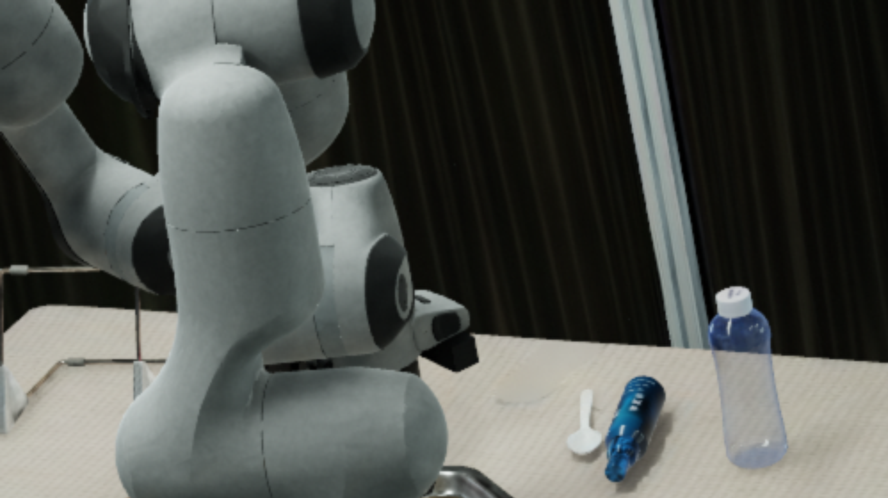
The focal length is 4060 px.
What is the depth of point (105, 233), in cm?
356.4
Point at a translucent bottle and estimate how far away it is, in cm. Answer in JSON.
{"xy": [755, 417], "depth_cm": 363.8}
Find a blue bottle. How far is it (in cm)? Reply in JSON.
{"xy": [632, 418], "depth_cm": 370.7}
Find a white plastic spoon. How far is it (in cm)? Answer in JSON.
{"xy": [582, 440], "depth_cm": 376.5}
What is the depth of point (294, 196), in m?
2.995
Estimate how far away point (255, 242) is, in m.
2.983
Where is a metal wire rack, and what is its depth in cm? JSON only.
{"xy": [8, 383], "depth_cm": 397.5}
